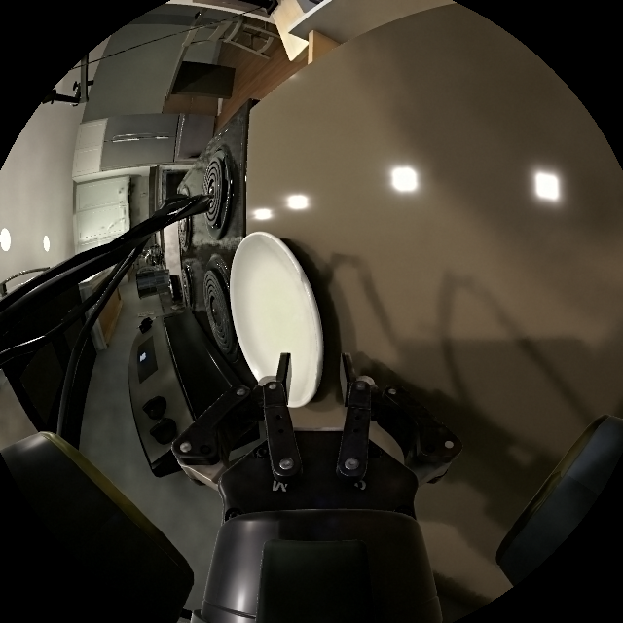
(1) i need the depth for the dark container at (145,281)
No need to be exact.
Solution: ~1.33 m.
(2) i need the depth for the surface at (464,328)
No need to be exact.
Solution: ~0.12 m.
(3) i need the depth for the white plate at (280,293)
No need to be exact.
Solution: ~0.26 m.
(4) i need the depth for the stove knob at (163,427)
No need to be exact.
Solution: ~0.35 m.
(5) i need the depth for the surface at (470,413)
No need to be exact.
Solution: ~0.12 m.
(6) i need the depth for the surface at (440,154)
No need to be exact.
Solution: ~0.10 m.
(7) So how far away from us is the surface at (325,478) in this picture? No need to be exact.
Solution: ~0.08 m.
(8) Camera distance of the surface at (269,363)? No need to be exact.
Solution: ~0.31 m.
